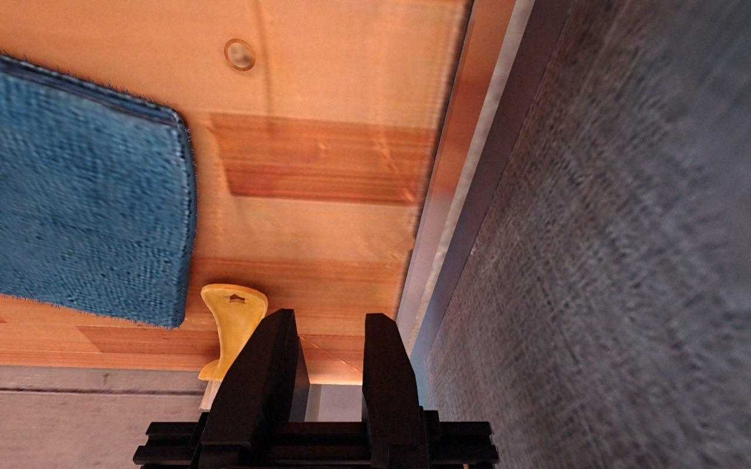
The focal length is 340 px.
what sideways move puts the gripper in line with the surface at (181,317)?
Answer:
Left 2.8 in.
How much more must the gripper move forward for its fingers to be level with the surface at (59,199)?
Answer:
0.2 in.
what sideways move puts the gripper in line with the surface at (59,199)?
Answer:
Left 3.2 in.
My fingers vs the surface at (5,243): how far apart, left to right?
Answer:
Left 4.5 in.
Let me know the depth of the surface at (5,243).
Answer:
4.7 in.
